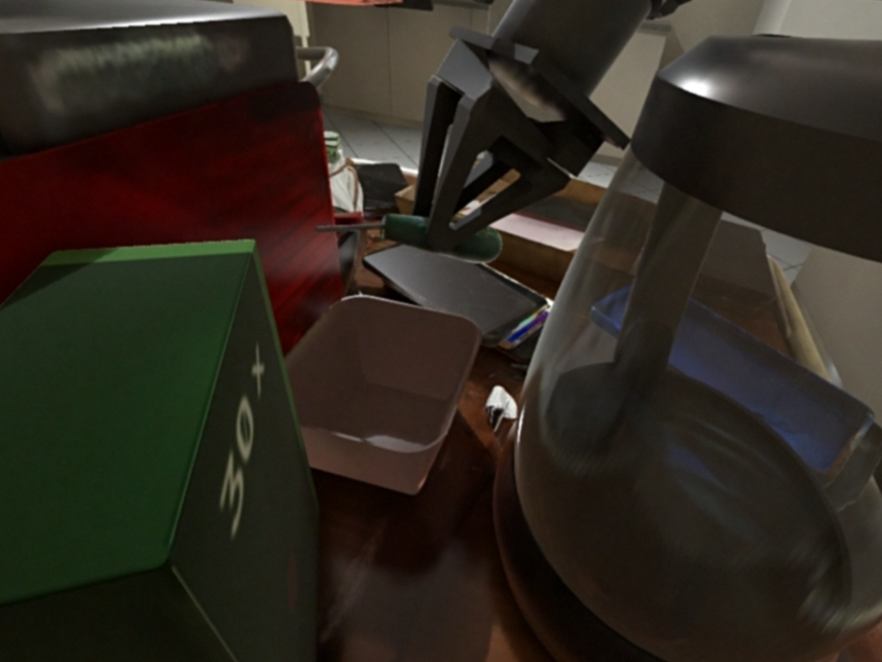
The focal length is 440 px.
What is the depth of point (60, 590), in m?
0.061
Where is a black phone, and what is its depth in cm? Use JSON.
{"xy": [527, 318], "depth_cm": 33.3}
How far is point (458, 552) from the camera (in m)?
0.219
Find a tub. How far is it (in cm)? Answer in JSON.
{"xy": [379, 351], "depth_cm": 29.5}
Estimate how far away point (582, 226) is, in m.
0.500
